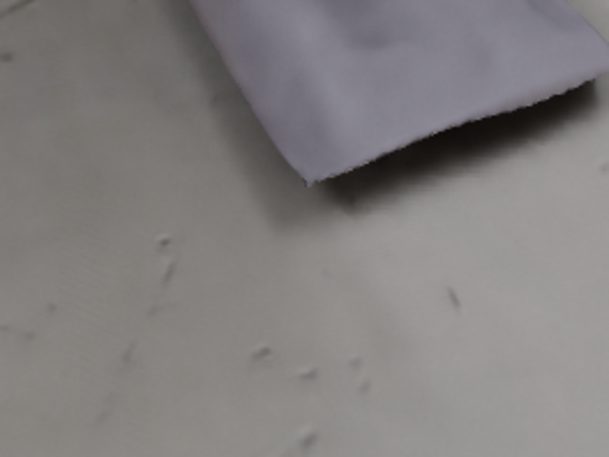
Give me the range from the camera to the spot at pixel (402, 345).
61.1cm.
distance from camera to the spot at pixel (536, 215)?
63.0cm.
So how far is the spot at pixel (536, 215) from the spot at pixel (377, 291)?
4.1cm.
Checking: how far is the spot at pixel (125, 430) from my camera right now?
59.9cm.
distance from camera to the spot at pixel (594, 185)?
63.5cm.
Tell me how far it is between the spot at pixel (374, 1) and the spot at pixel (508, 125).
4.2cm.
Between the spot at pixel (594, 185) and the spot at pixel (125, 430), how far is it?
12.1cm.
